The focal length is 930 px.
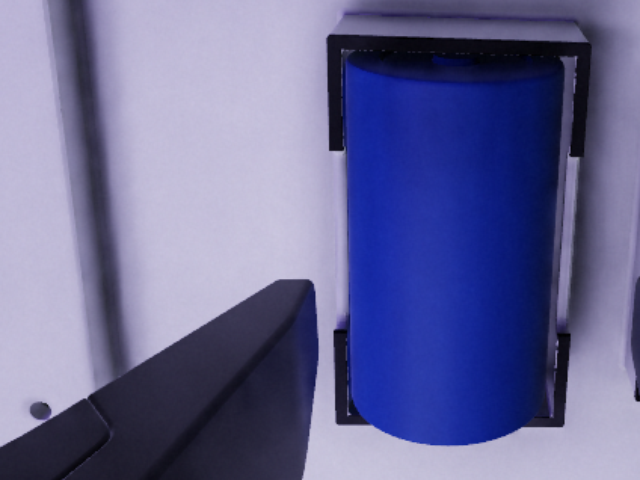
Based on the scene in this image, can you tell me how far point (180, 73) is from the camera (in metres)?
0.162

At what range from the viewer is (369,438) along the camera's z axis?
185 millimetres

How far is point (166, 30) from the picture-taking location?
0.524 feet

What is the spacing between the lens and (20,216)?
0.546ft

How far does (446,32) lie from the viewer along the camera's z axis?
13.8cm

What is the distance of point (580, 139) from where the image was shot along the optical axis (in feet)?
0.446

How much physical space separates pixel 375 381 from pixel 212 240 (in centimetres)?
4.4

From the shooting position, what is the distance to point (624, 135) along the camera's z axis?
6.10 inches

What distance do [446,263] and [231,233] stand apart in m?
0.052

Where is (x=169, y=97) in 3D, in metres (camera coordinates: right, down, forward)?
(-0.025, -0.024, 0.164)

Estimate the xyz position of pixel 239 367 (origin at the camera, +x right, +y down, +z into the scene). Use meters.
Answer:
(-0.006, 0.011, 0.081)

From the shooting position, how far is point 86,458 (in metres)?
0.067

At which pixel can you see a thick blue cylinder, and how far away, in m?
(446, 192), 0.129 m

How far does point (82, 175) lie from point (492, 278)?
74 mm
